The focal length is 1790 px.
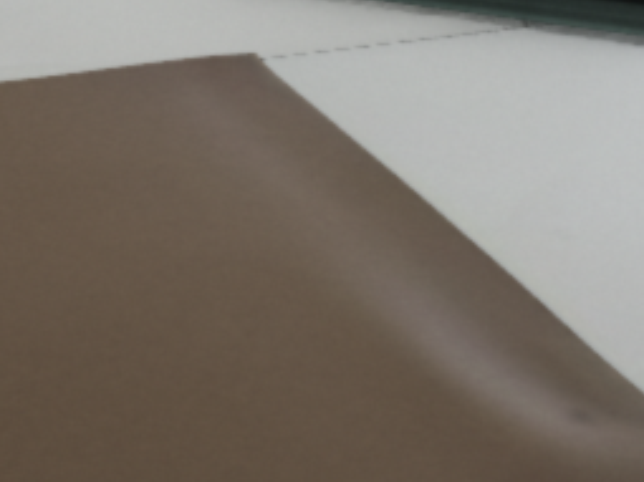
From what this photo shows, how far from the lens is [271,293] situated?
0.713m

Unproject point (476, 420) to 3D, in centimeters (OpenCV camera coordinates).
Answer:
(5.5, 6.4, 63.6)

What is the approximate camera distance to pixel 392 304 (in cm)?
71.2

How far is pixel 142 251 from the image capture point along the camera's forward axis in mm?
744

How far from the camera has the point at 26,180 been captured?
80.7 centimetres

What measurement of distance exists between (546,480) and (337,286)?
0.495ft

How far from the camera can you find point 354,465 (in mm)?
607

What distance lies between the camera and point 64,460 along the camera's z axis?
0.601 meters

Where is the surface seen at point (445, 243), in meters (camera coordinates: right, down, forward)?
(0.053, 0.001, 0.776)

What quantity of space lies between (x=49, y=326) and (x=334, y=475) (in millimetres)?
143

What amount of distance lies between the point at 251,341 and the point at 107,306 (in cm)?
6.2

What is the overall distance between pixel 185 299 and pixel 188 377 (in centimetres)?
6.1

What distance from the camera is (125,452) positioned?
1.992 feet

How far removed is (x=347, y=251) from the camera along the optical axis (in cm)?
75.4

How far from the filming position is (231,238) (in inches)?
29.84

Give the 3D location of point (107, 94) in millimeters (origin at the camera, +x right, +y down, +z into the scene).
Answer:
(-110, -75, 911)

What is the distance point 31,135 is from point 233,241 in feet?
0.501
